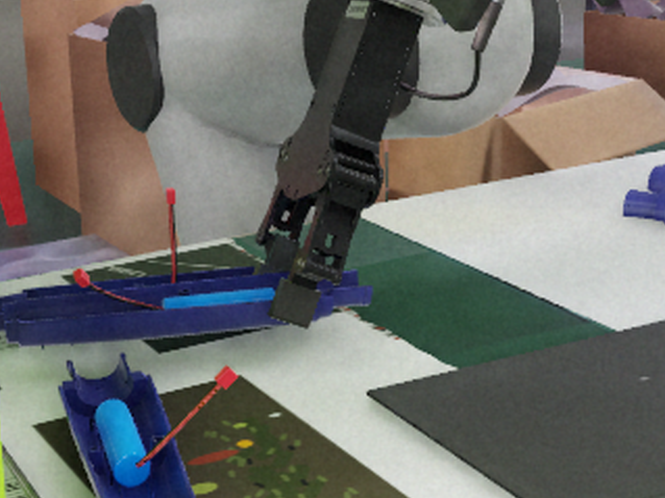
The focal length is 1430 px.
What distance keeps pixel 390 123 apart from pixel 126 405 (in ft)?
1.398

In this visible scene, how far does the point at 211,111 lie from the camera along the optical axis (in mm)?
1160

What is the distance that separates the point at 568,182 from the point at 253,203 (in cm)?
31.9

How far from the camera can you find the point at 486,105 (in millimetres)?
957

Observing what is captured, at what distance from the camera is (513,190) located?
3.008 feet

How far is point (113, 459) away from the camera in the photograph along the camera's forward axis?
0.535 meters

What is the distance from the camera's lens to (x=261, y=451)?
1.879ft

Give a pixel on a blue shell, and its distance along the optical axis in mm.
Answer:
(136, 453), 533 mm

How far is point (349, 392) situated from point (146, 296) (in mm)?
109

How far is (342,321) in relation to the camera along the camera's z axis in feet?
2.309

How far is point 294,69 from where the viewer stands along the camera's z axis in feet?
3.340

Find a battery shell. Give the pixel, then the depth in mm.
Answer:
(32,328), 622 mm

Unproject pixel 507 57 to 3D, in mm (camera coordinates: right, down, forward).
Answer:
(115, -126, 942)

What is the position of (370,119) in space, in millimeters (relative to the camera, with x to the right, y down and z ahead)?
(17, -58, 642)

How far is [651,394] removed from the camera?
60.8 cm
